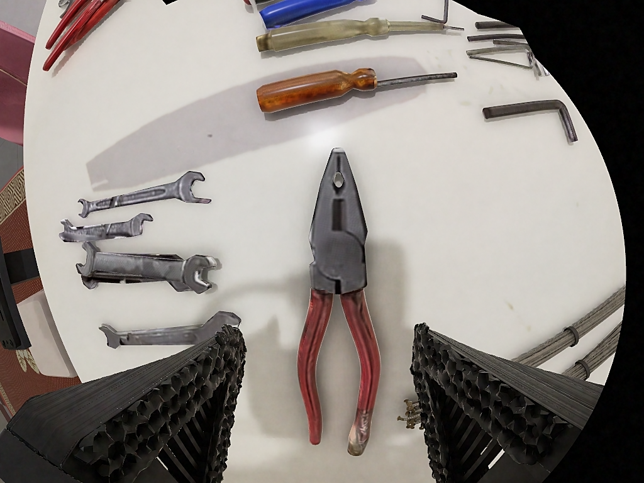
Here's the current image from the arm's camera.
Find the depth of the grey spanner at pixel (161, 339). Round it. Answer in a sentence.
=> Measured from the camera, the grey spanner at pixel (161, 339) is 17 cm away.
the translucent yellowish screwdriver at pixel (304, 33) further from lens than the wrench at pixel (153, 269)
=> No.
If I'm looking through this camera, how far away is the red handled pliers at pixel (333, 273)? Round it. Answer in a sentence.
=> From the viewpoint of this photo, the red handled pliers at pixel (333, 273) is 15 cm away.
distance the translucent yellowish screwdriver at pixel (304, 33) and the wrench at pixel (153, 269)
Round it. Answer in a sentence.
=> The wrench at pixel (153, 269) lies at a distance from the translucent yellowish screwdriver at pixel (304, 33) of about 17 cm.
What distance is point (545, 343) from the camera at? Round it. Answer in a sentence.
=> From the lens, point (545, 343) is about 16 cm away.
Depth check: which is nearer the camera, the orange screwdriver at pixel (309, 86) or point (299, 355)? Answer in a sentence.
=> Between the orange screwdriver at pixel (309, 86) and point (299, 355), the lens is nearest to the orange screwdriver at pixel (309, 86).
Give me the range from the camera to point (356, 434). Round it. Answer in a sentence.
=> The range from the camera to point (356, 434) is 16 cm.
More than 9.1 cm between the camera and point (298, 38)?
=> Yes.
